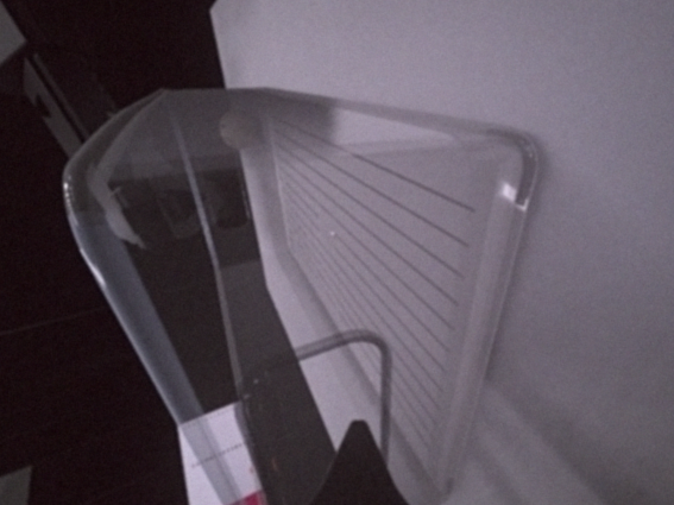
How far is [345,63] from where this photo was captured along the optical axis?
0.132 metres

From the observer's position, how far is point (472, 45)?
0.073 m

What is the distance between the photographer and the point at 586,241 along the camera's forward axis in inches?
2.34

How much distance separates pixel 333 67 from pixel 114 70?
166.2 centimetres

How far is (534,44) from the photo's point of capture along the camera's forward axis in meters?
0.060

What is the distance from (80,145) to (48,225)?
1430 mm

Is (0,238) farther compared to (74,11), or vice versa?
(0,238)

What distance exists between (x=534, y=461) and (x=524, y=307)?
0.047 m

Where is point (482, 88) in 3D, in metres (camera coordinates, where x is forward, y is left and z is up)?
(0.073, -0.034, 0.039)

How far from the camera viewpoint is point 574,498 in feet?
0.252

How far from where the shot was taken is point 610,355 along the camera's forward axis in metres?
0.060

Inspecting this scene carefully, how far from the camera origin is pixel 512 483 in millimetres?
98

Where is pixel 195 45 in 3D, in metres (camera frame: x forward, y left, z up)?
(1.430, 0.615, 0.914)

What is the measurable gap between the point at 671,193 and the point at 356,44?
111 millimetres

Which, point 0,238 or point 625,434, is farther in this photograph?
point 0,238

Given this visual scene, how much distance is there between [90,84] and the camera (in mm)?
375
